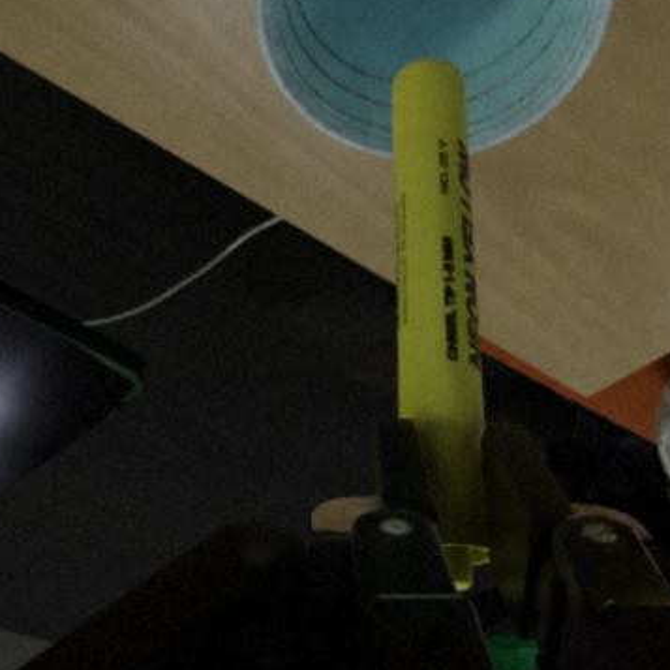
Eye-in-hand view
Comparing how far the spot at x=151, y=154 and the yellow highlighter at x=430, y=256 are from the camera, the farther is the spot at x=151, y=154.
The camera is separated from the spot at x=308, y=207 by 45.2 centimetres.
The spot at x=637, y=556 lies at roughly 12.0 centimetres from the camera.
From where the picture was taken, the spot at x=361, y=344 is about 176.0 centimetres away.
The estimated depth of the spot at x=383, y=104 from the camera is 28.3 centimetres.
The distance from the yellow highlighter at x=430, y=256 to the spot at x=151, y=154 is 128.0 centimetres.
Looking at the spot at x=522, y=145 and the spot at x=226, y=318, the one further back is the spot at x=226, y=318.
